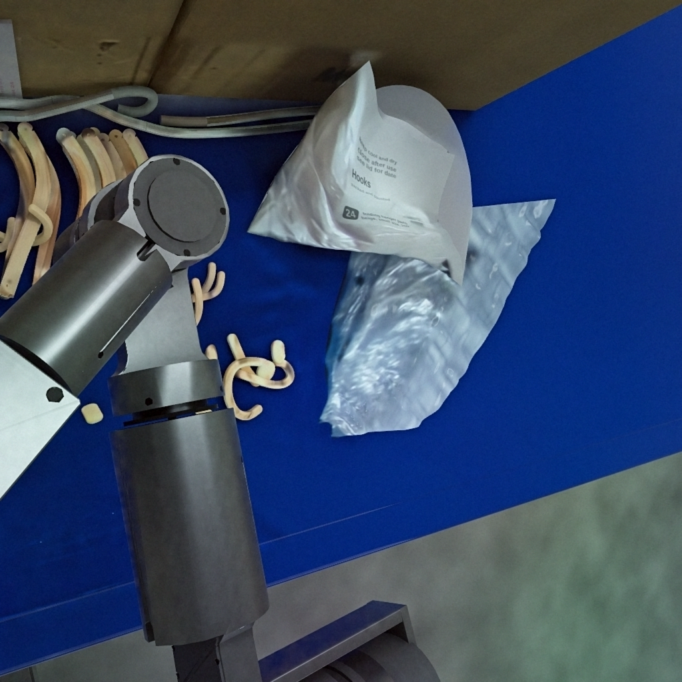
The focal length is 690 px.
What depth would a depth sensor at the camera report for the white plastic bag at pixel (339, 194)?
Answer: Approx. 54.9 centimetres
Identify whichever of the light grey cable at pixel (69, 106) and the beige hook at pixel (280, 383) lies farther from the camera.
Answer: The beige hook
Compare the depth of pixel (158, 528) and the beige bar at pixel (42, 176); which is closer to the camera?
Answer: Pixel (158, 528)
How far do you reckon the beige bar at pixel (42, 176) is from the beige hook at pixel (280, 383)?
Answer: Approx. 25.2 centimetres
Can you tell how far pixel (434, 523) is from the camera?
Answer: Approx. 71.1 centimetres
